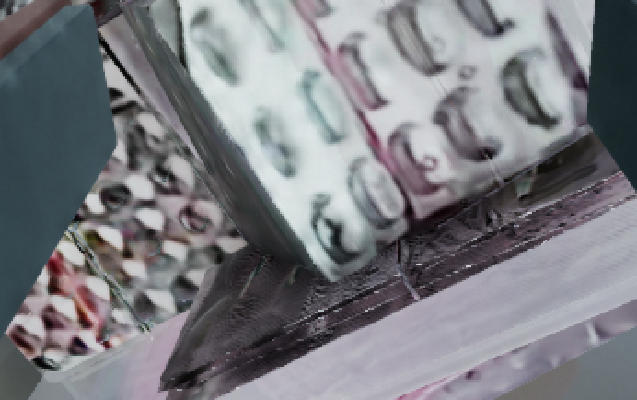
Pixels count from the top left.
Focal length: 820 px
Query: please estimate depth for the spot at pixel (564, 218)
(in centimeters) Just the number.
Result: 17.4
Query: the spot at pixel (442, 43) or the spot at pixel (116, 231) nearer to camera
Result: spot at pixel (442, 43)
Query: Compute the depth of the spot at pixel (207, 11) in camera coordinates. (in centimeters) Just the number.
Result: 17.2
